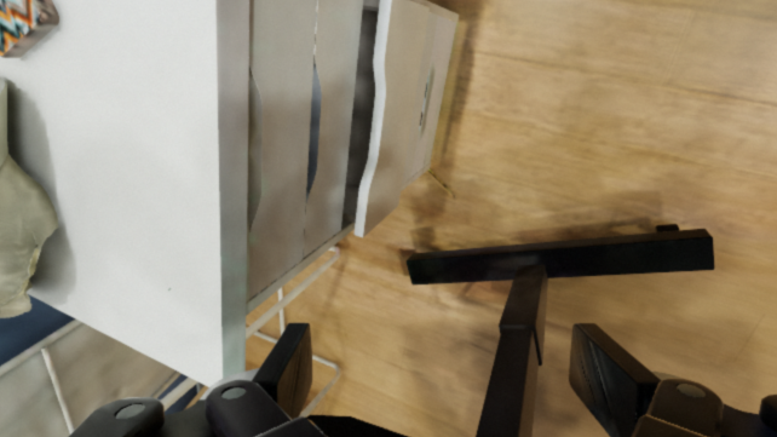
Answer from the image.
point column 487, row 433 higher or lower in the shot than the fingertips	Lower.
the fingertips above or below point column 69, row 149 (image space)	Below.
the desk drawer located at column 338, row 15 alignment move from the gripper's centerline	Left 8 cm; up 22 cm.
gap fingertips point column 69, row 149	41 cm.
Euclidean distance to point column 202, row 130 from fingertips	26 cm.
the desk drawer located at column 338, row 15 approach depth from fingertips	33 cm.
